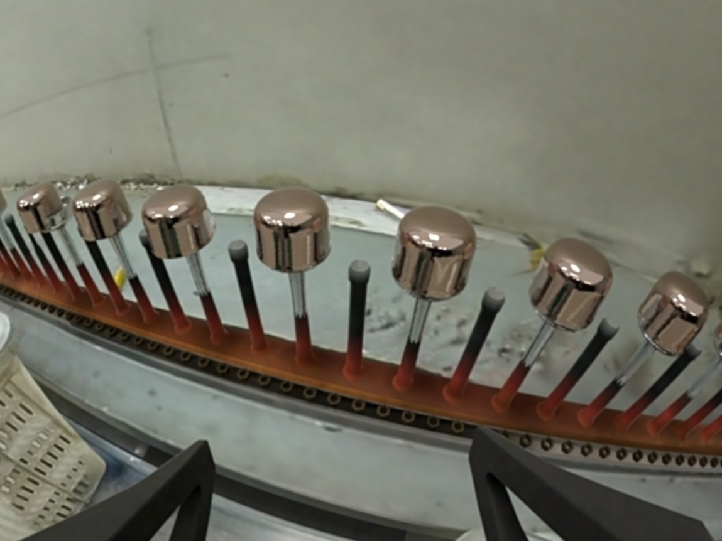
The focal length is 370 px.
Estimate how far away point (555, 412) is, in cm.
31.7
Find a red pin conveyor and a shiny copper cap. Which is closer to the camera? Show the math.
Red pin conveyor: pixel (481, 404), depth ~ 33.1 cm
Shiny copper cap: pixel (295, 220), depth ~ 22.8 cm
Compare the depths: 22.8 < 33.1
Closer to the camera: shiny copper cap
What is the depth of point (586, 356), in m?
0.25
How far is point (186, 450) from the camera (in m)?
0.10
